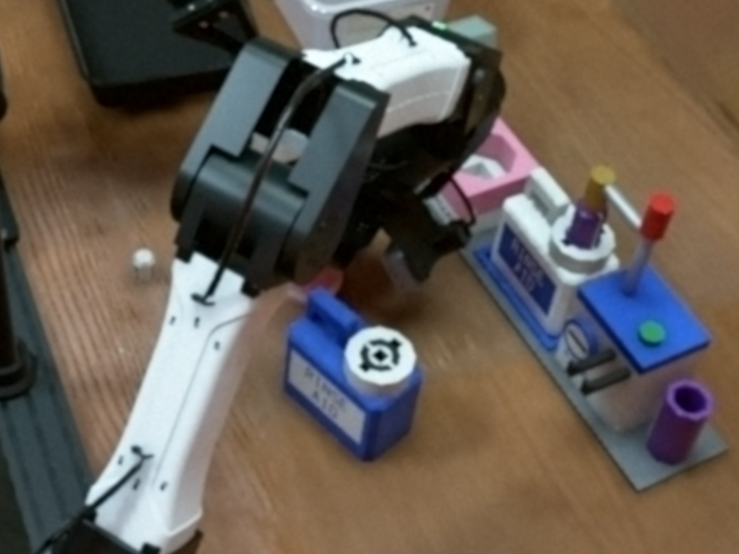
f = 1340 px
What's the camera's distance to the canister at pixel [329, 356], in millimeters?
1072
Please work out how wide the canister at pixel [329, 356] is. [millimeters]
130
